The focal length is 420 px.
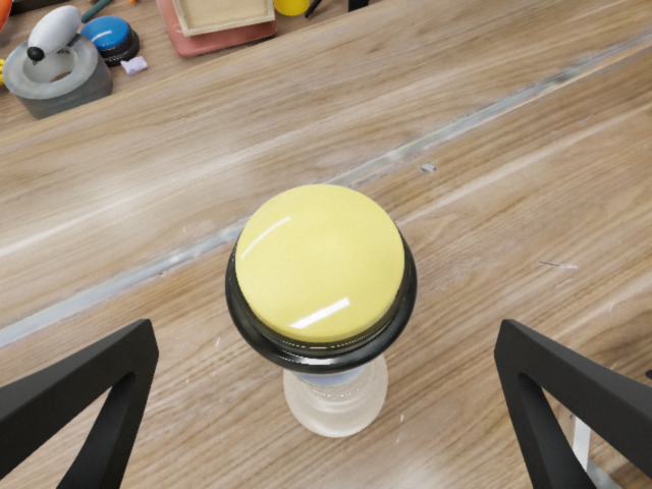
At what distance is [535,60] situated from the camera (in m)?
0.57

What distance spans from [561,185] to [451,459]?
0.32 meters

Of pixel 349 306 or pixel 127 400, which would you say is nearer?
pixel 127 400

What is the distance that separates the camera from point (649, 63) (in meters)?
0.57

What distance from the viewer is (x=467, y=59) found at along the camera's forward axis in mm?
575

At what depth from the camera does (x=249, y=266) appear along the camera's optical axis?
168 millimetres

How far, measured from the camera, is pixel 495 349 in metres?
0.12

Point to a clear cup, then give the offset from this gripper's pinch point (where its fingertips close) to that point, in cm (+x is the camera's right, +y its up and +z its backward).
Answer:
(320, 406), offset (-0.4, -8.8, -17.4)

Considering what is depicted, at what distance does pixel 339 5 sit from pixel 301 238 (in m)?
0.73

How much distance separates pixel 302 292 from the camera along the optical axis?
0.525 feet

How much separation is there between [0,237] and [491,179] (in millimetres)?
549

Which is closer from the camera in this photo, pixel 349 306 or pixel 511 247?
pixel 349 306

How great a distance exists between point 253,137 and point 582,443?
0.45m

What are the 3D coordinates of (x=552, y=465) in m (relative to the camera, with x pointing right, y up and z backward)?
(0.052, -0.051, -0.096)

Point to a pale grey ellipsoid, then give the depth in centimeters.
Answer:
[61, 19], 60.8 centimeters

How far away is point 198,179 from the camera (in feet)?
1.59

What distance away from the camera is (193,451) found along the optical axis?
1.163ft

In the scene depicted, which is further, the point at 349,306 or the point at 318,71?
the point at 318,71

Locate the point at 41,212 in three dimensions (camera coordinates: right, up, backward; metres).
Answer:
(-0.319, 0.036, -0.468)
